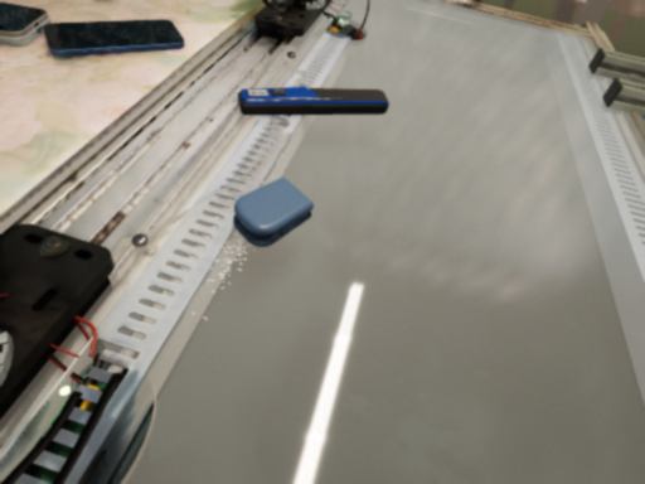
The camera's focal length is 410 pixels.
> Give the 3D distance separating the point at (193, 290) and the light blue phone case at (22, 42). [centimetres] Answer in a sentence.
It comes to 39.9 centimeters.
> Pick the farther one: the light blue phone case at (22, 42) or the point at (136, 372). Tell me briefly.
The light blue phone case at (22, 42).
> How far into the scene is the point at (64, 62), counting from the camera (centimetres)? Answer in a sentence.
The camera is 44.9 centimeters from the point at (64, 62).
